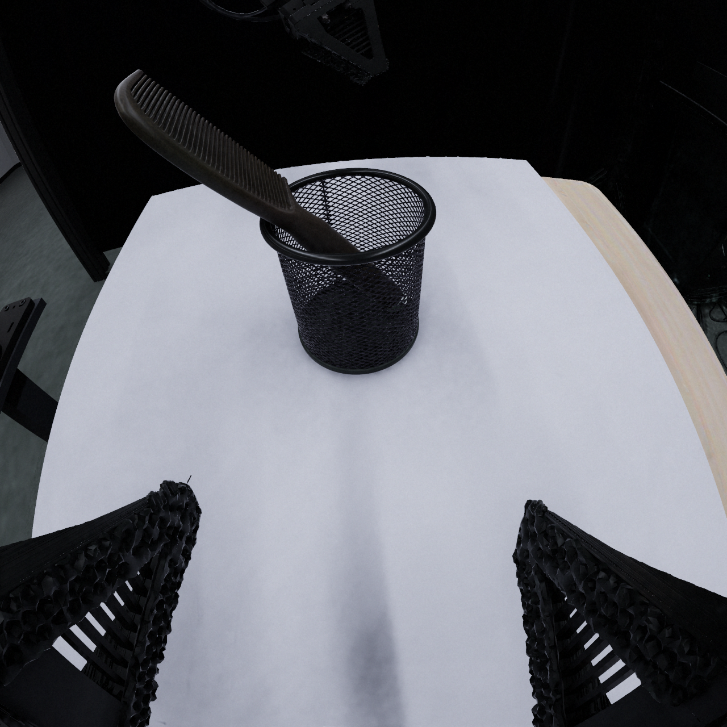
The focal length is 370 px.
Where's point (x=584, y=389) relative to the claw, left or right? That's right.
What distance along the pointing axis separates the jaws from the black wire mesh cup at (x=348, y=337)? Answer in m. Approximately 0.167 meters.
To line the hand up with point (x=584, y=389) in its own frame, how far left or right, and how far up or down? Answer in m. You'd move 0.149 meters to the right and 0.026 meters down.
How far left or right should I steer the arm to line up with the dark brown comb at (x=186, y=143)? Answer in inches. About 2.8 inches to the left.
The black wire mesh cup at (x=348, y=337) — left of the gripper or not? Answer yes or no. yes
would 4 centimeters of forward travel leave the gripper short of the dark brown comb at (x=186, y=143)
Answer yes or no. yes
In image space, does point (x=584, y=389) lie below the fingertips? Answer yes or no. No.
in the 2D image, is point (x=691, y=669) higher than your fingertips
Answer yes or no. No.
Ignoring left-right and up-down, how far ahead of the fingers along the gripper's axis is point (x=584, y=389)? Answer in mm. I'd say 131 millimeters.
